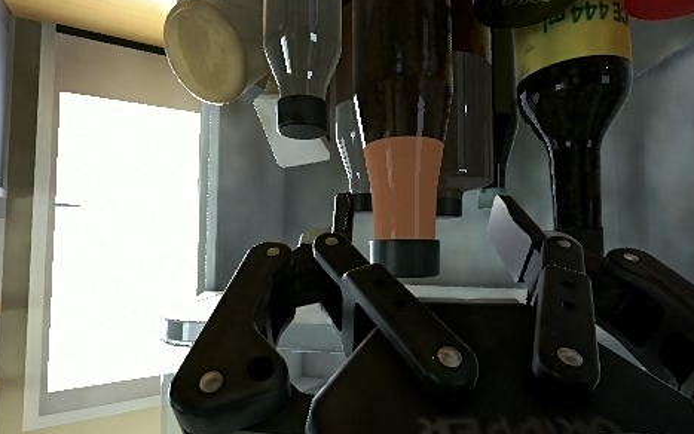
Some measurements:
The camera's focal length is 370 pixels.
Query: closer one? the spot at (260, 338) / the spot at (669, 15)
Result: spot at (260, 338)
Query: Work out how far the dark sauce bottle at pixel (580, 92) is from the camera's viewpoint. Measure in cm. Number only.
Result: 21.4
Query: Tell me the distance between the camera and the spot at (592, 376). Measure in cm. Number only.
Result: 7.2
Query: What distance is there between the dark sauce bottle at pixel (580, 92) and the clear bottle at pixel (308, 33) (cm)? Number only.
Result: 16.1
